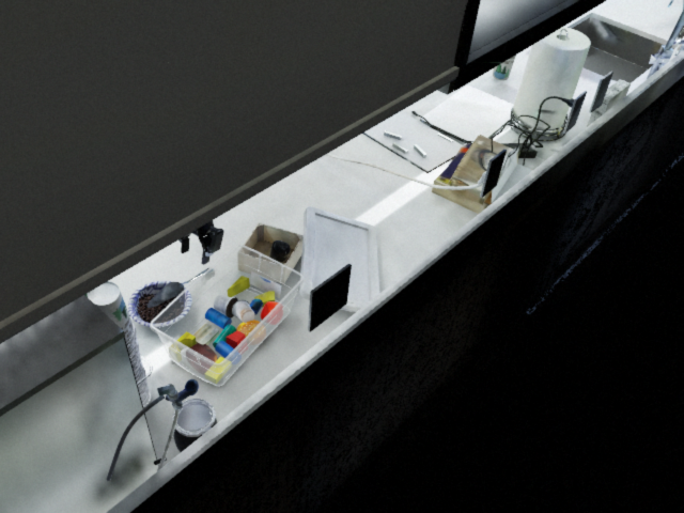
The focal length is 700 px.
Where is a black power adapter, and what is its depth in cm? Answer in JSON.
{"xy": [522, 154], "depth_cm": 226.7}
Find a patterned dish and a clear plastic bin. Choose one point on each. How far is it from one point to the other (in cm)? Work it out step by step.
Patterned dish: at (153, 288), depth ≈ 171.3 cm
Clear plastic bin: at (205, 288), depth ≈ 165.5 cm
Gap across the image ≈ 14.0 cm
Depth gap = 171.3 - 165.5 = 5.8 cm
Total distance = sqrt(gap across the image^2 + depth gap^2) = sqrt(14.0^2 + 5.8^2) = 15.2 cm
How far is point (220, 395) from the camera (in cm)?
153.3
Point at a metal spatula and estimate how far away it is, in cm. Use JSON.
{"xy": [172, 288], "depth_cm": 170.1}
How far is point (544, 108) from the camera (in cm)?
229.4
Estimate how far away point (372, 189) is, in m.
2.106
